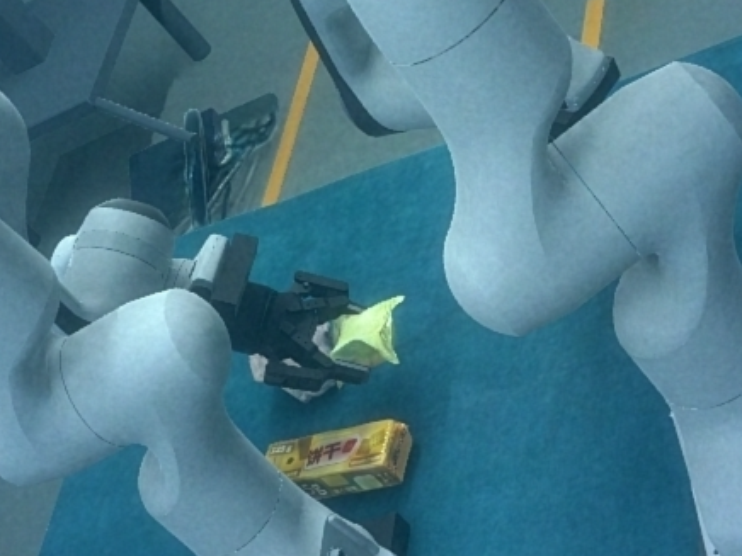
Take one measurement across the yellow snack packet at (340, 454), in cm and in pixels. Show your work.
Actual span ≈ 6.7 cm
Opposite edges: (335, 430), (348, 492)
Span in pixels = √((348 − 335)² + (492 − 430)²) = 63 px
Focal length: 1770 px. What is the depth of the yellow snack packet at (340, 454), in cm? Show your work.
Distance from the camera = focal length × actual span / span in pixels = 1770 × 6.7 / 63 = 188.2 cm
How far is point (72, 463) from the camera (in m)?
1.547
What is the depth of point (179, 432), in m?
1.527
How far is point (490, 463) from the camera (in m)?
1.744
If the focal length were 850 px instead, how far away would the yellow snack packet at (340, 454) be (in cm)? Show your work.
Distance from the camera = focal length × actual span / span in pixels = 850 × 6.7 / 63 = 90.4 cm
